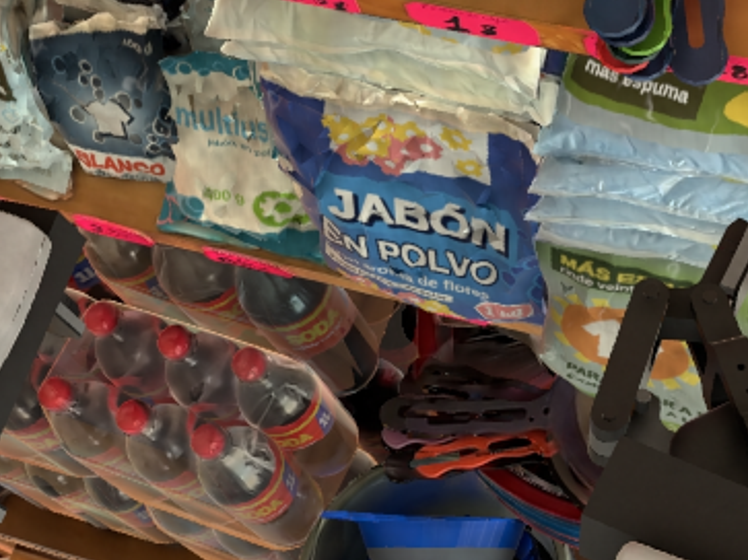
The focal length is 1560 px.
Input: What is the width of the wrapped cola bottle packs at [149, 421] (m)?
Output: 0.28 m
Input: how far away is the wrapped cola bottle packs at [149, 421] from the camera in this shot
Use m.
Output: 1.27 m
